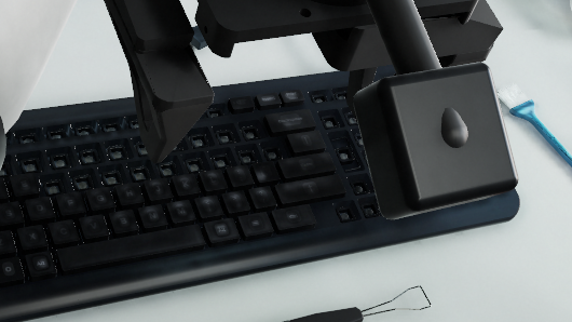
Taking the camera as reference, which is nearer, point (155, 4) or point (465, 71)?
point (465, 71)

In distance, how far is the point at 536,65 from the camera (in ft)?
3.307

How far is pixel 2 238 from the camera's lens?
758mm

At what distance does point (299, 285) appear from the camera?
2.672 feet

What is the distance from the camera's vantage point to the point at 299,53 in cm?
94.9

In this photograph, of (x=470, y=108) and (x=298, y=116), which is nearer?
(x=470, y=108)

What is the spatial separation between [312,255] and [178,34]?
16.49 inches

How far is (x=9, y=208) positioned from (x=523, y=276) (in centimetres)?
35.4

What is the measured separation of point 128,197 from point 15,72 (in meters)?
0.586

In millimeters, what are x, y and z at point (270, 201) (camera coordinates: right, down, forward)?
(-10, 27, 824)

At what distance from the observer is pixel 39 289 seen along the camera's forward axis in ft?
2.460

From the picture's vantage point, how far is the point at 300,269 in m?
0.823

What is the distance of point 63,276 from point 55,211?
0.047m

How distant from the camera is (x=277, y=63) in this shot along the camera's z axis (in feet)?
3.075

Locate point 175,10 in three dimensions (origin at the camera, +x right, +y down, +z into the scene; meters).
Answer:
(-0.037, -0.051, 0.424)

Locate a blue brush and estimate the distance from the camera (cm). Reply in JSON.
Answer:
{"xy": [516, 105], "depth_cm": 96.4}

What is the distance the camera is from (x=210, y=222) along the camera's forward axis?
2.632 ft
